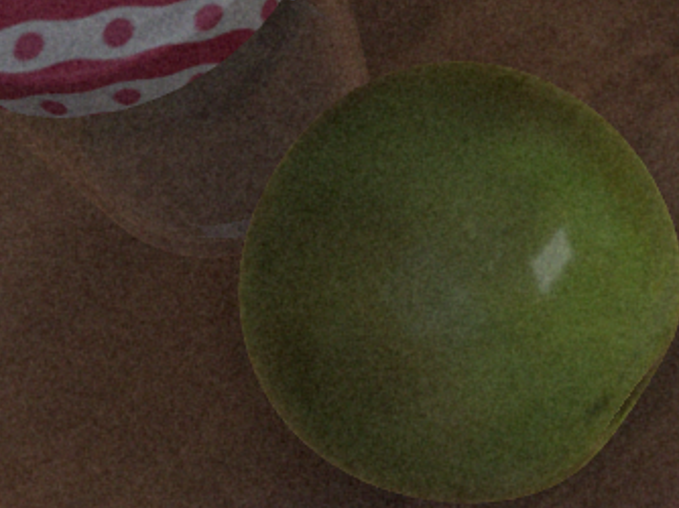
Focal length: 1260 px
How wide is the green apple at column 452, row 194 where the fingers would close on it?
around 7 centimetres
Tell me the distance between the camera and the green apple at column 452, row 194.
around 20 centimetres
